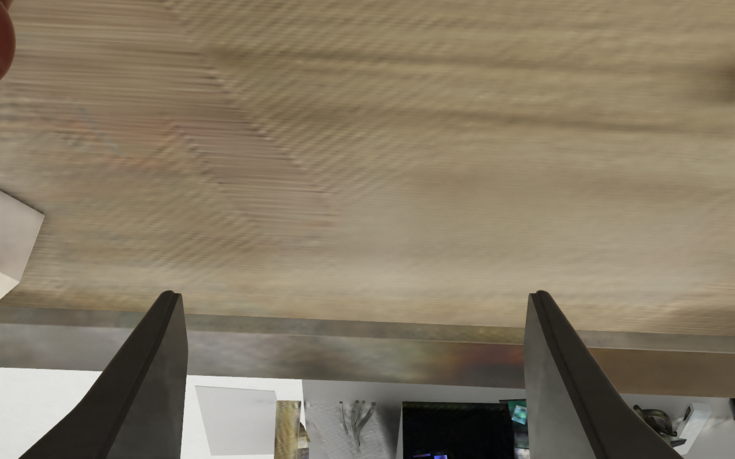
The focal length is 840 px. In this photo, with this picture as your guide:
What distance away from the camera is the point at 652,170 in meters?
0.259

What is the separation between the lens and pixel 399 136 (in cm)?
25.0

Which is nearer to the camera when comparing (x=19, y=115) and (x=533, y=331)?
(x=533, y=331)

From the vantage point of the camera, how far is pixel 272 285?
0.304m

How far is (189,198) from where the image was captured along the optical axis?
0.890 feet

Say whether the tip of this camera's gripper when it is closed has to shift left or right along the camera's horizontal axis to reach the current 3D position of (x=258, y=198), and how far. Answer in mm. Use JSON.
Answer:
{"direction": "left", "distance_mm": 33}

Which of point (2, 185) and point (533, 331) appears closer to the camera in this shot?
point (533, 331)

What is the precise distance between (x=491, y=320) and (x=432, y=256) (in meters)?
0.044

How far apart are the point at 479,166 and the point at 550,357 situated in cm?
15.0

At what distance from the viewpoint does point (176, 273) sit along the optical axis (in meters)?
0.300

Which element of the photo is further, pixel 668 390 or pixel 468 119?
pixel 668 390

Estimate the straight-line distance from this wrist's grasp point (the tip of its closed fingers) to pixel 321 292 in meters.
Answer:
0.176

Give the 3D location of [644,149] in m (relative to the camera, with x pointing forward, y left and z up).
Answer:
(0.253, -0.084, 0.024)

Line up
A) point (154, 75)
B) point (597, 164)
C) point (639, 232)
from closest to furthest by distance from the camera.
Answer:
point (154, 75), point (597, 164), point (639, 232)

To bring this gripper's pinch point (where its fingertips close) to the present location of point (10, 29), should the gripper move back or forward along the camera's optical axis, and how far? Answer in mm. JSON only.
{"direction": "forward", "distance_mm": 36}

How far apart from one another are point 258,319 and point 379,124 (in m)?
0.117

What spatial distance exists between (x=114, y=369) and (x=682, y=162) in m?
0.200

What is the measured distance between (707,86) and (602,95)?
0.029 metres

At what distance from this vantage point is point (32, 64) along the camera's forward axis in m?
0.233

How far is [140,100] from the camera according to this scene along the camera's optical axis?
242 millimetres

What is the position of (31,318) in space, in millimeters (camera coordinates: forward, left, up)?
(327, 131, -35)

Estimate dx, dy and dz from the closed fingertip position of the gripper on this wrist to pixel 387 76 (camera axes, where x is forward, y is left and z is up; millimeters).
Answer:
(103, -7, 58)

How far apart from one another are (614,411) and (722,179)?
7.18 inches

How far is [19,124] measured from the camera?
249mm

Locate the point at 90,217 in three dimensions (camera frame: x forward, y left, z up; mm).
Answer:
(279, 92, 4)

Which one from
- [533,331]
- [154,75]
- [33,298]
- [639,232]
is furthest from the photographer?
[33,298]

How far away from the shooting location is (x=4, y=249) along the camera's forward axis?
0.851 feet
